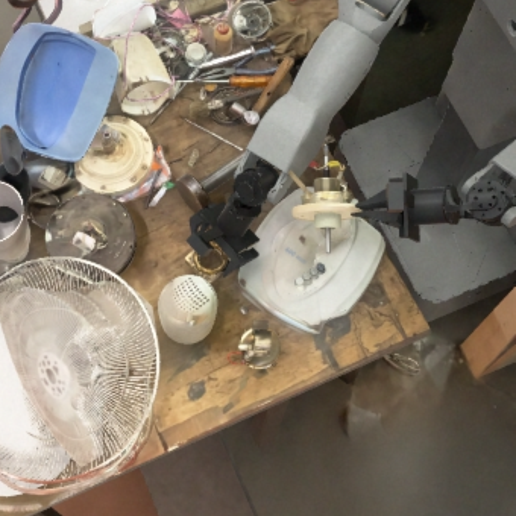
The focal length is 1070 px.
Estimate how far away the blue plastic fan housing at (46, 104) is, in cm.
221.6
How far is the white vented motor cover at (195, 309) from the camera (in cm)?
192.6
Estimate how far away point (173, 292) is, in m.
1.928
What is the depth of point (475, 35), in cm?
200.9
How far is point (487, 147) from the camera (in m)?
2.269
